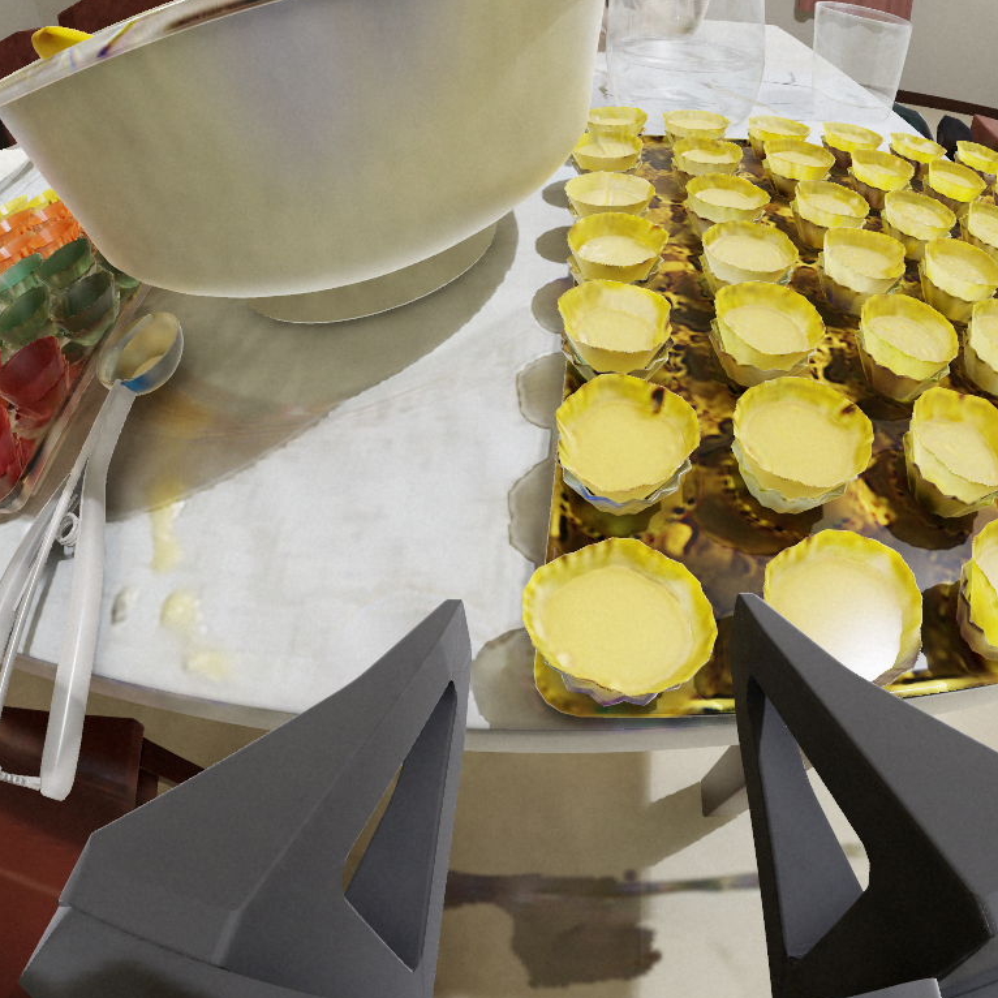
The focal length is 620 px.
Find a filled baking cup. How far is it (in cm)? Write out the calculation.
Position in the image: (596, 611)
Edge pixels: (540, 652), (700, 587)
Apparent span = √((700 − 540)² + (652 − 587)²) = 173 px
Real span ≈ 3.9 cm
Depth = focal length × real span ÷ apparent span = 620 × 3.9 ÷ 173 = 14.0 cm
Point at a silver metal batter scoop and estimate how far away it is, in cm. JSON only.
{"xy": [143, 352], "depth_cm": 24.4}
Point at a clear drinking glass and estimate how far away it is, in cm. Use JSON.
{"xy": [856, 85], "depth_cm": 39.6}
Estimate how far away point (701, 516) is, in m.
0.177
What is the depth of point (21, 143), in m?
0.136
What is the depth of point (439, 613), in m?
0.098
